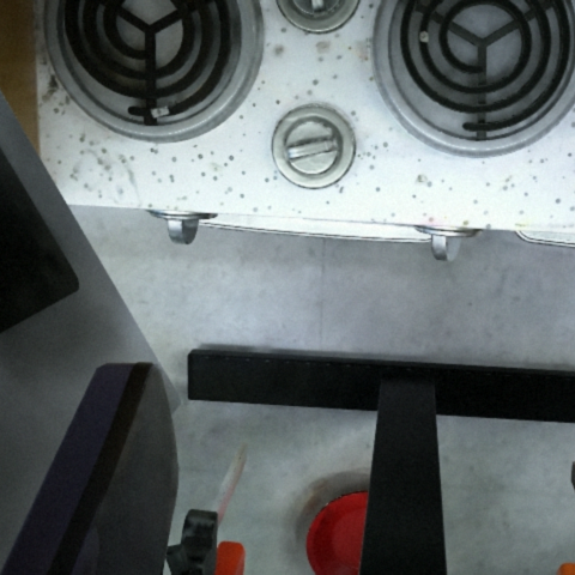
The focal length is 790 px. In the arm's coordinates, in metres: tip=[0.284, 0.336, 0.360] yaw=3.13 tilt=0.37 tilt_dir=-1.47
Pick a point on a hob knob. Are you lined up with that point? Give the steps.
Hob knob: pixel (306, 151)
Where the gripper would land: (412, 159)
Gap right in the image ≈ -0.065 m
Gap up in the image ≈ 0.006 m
Image right, in the arm's axes = (cos(yaw), sin(yaw)) = (cos(3.13), sin(3.13)) = (-1.000, 0.012)
Image up, in the arm's axes = (-sin(yaw), cos(yaw)) = (-0.012, -1.000)
Move = gap right · image right + gap up · image up = -0.065 · (-1.000, 0.012) + 0.006 · (-0.012, -1.000) = (0.065, -0.007) m
Target = tip + move = (0.284, 0.336) + (0.065, -0.007) = (0.349, 0.329) m
Length of the move = √(0.065² + (-0.007)²) = 0.065 m
Lined up (within 0.02 m)? 0.065 ≥ 0.02, so no
